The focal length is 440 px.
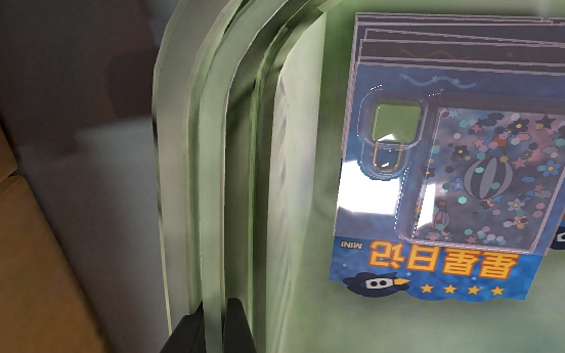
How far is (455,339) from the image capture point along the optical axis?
23.7 centimetres

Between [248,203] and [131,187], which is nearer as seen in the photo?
[248,203]

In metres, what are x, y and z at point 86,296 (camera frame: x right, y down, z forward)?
(-0.171, 0.104, 0.377)

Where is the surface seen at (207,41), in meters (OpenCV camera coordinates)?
(-0.013, -0.024, 0.075)

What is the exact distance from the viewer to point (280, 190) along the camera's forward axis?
0.470 ft

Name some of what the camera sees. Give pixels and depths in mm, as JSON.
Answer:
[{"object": "blue packet", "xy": [487, 156], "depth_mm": 178}]

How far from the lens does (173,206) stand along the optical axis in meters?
0.093

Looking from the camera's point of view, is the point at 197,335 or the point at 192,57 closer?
the point at 192,57

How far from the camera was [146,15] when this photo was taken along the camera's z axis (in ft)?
0.828

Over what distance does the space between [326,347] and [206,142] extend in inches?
6.80

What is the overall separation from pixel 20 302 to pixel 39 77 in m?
0.156

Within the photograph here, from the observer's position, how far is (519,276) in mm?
222

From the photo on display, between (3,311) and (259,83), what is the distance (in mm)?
279

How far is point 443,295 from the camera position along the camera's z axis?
23.1cm

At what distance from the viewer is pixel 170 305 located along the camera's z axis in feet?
0.352

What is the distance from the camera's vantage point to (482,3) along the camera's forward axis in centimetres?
23.8

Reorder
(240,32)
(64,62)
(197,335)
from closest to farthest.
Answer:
(240,32)
(197,335)
(64,62)

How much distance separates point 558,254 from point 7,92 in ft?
1.224
